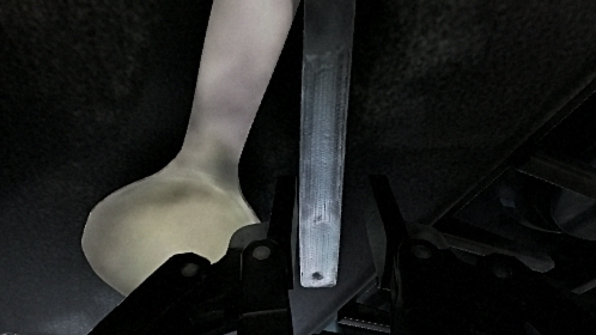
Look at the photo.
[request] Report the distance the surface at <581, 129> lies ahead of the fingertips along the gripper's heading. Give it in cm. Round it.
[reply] 6 centimetres
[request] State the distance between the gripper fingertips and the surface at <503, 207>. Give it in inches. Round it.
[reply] 7 inches
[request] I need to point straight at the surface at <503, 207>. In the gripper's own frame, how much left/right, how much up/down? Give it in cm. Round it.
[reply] 13 centimetres to the right; 8 centimetres down
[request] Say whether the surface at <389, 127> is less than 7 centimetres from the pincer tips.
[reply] Yes
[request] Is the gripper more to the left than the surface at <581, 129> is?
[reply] Yes
